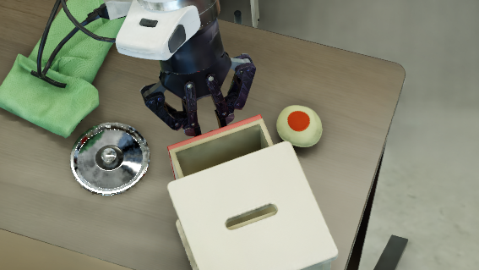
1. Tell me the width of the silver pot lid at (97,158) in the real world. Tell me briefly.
I'd say 0.10 m.
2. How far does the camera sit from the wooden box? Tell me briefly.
Close to 1.43 m.
